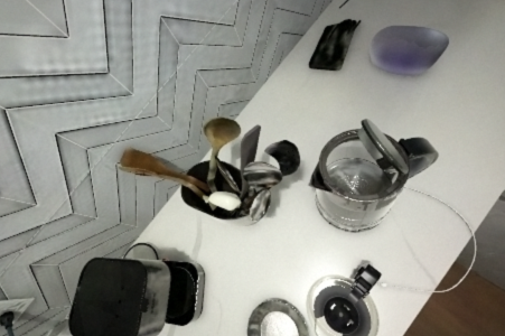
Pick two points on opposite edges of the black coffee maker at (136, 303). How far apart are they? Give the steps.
Physical size ~ 28.5 cm
Opposite edges: (72, 302), (202, 306)
Apparent size = sqrt((202 - 72)**2 + (306 - 302)**2) = 130 px
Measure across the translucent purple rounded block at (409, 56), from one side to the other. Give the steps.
Physical size ~ 12.2 cm
Opposite edges: (409, 25), (409, 76)
Apparent size = 76 - 25 = 51 px
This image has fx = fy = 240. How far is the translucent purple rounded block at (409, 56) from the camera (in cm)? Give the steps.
Distance from the camera = focal length * physical size / apparent size = 240 * 12.2 / 51 = 57.4 cm
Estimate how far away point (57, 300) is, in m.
0.662
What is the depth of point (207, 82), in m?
0.633
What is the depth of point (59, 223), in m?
0.541
